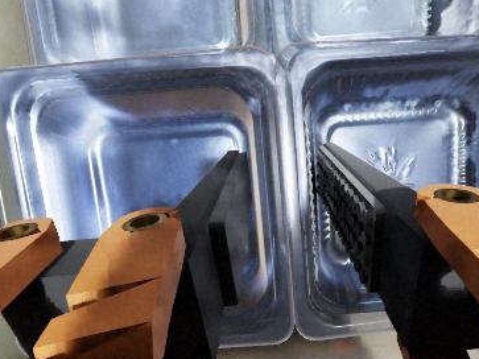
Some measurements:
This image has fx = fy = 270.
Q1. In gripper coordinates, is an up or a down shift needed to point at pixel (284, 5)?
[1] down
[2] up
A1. 2

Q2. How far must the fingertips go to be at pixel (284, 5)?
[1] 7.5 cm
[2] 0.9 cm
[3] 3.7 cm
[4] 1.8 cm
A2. 1

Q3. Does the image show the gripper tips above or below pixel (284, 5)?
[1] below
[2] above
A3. 1

